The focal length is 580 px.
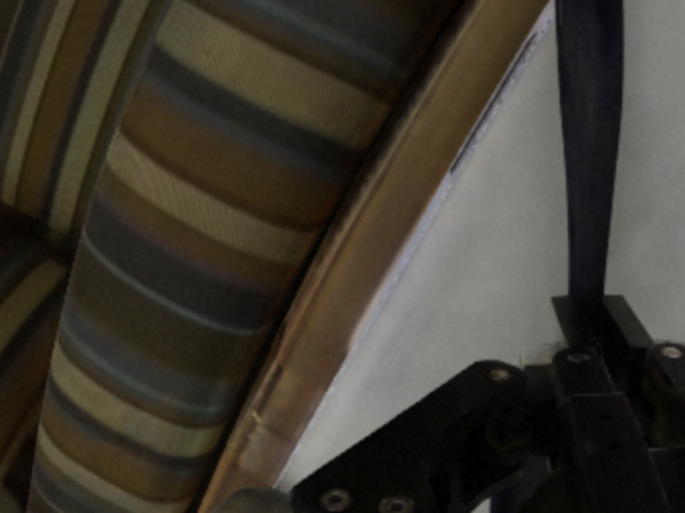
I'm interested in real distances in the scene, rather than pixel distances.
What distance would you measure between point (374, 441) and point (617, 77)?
108mm

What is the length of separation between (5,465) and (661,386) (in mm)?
442

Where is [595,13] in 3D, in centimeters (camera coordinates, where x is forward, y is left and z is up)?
(12.9, -6.3, 6.4)

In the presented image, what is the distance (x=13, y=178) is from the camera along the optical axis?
495 mm

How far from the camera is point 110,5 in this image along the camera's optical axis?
42.5 cm

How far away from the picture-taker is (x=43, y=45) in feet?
1.47

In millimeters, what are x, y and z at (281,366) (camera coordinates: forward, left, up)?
(261, 29, -50)

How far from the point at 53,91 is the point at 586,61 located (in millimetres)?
469

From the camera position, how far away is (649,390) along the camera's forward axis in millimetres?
113

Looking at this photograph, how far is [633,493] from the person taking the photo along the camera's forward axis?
0.225 feet

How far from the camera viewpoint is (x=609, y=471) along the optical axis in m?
0.07

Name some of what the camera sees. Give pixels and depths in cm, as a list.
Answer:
- dark spoon [589, 186]: 14.1 cm

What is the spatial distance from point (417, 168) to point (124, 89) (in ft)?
1.09

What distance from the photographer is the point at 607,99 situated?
0.13m

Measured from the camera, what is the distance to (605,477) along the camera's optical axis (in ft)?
0.24
